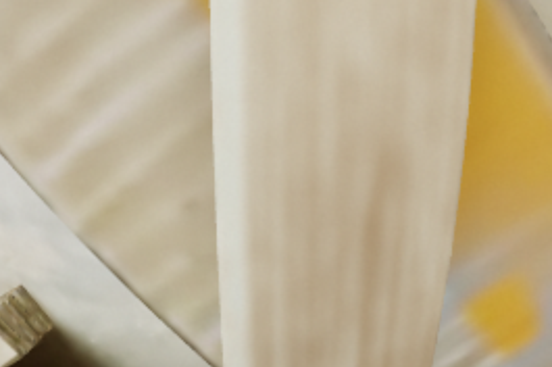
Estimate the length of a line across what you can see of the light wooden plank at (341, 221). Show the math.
Physical size ≈ 4.7 cm
Edge pixels: (217, 221), (455, 221)
Apparent size = 455 - 217 = 238 px
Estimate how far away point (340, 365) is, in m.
0.122
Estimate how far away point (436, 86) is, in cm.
10.5
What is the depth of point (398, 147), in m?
0.108
